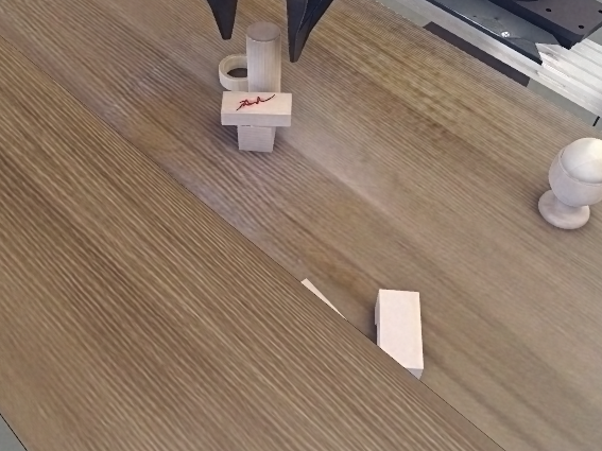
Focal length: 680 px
Input: Of the wooden egg cup seen at [562, 211] and point [265, 409], which one is farther from the camera?
Output: Looks like the wooden egg cup seen at [562, 211].
Input: Of point [272, 380] and the small wooden block seen at [262, 142], which one is farther from the camera?
Output: Looks like the small wooden block seen at [262, 142].
Input: Please report the distance between the lens and point [179, 103]. In metres, please.
Output: Depth: 0.654 m.
Input: Now determine: the flat wooden block seen at [236, 104] or point [36, 34], which is farther from the camera?
Output: Point [36, 34], it's more distant.
Input: How far does the wooden cylinder seen at [265, 33] lie from the point of view of this shot, in metres?
Output: Close to 0.577 m.
Input: Is the camera more than 1 m away from point [600, 275]? True or false?
Output: false
Input: how far is it point [600, 275] to the flat wooden block seen at [236, 104]
In metres, please.
Output: My estimate is 0.333 m.
Input: The wooden egg cup seen at [562, 211] from the wooden cylinder seen at [265, 33], distance, in metres?
Output: Just about 0.293 m.
